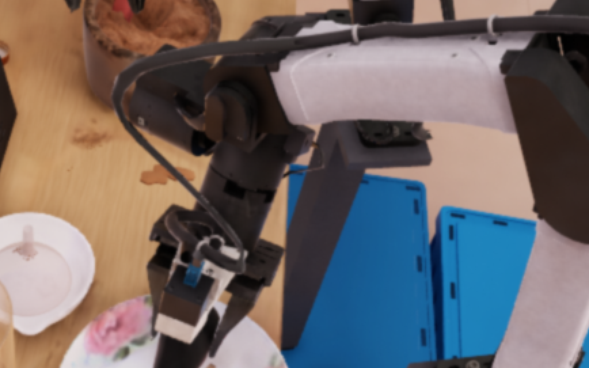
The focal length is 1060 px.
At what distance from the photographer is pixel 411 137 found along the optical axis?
1.13 metres

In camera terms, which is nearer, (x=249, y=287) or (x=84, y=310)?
(x=249, y=287)

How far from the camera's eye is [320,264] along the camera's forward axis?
143.4 cm

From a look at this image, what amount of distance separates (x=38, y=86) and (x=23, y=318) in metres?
0.29

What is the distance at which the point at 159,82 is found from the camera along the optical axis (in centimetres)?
80.0

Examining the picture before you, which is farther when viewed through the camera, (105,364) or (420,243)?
(420,243)

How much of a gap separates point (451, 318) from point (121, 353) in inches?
35.54

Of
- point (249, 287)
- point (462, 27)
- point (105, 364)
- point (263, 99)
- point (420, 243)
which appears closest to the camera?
point (462, 27)

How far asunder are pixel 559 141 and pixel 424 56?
10.3 cm

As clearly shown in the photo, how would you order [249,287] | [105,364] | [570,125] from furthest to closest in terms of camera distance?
1. [105,364]
2. [249,287]
3. [570,125]

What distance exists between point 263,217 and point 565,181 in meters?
0.27

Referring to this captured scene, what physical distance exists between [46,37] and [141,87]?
37.8 centimetres

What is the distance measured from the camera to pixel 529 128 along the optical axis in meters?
0.61

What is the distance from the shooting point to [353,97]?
0.70 m

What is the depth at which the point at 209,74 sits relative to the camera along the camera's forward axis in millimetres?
740

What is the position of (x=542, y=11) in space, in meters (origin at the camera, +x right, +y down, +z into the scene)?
(0.151, -0.105, 0.645)

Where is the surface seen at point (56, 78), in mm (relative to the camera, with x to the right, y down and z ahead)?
(-250, -111, 1118)

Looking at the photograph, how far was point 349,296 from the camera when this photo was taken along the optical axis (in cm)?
170.5

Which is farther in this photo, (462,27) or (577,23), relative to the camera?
(462,27)

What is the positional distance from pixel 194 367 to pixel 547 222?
12.91 inches

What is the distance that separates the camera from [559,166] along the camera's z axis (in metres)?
0.62

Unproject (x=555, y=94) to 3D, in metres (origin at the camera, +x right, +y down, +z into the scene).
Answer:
(0.145, -0.050, 0.586)

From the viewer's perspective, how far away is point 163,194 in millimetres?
1052
